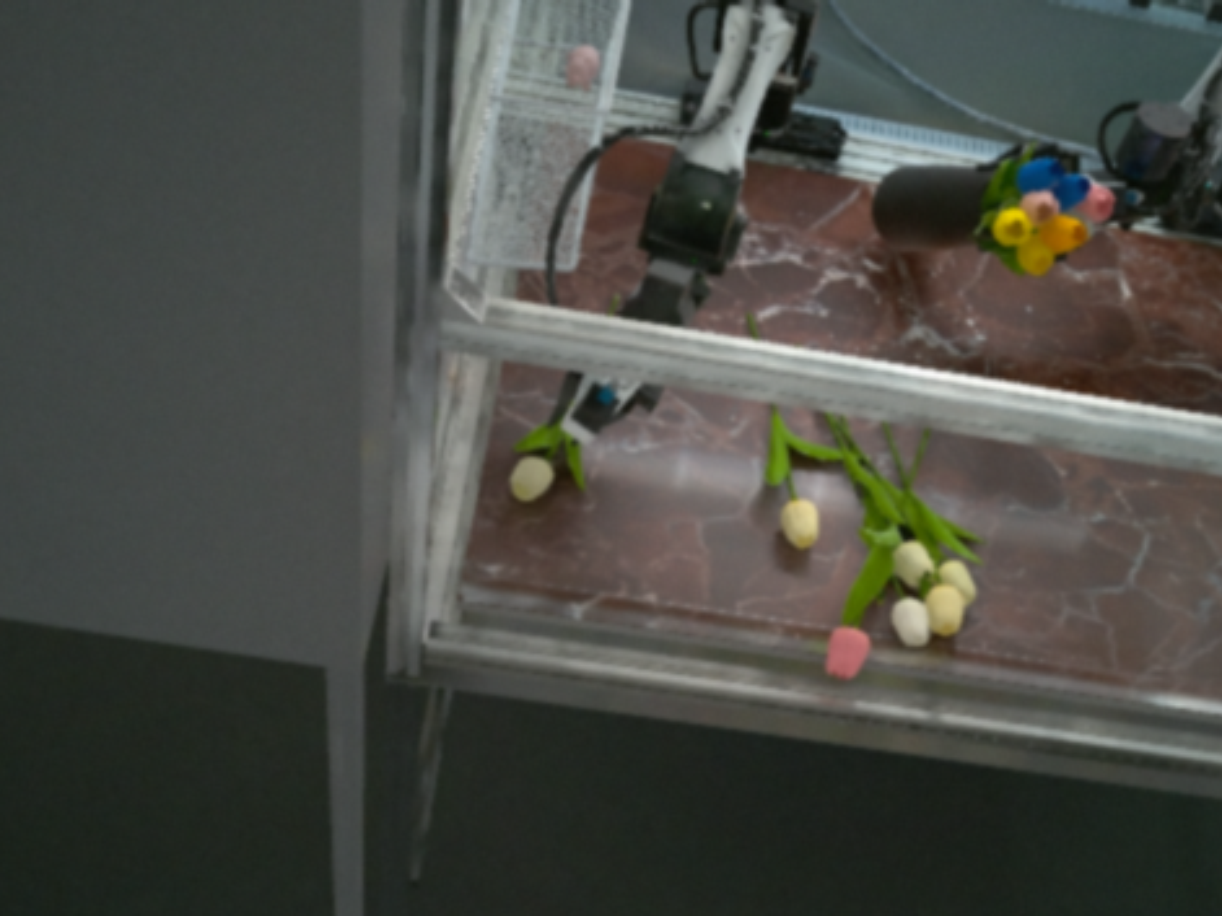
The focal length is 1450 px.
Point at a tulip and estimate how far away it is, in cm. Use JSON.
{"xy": [841, 655], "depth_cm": 131.6}
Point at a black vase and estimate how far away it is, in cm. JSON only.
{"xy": [930, 221], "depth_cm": 154.7}
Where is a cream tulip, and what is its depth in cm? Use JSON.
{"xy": [795, 522], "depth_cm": 139.1}
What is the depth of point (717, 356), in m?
0.997
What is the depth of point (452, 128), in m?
0.872
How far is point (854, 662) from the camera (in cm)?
131.6
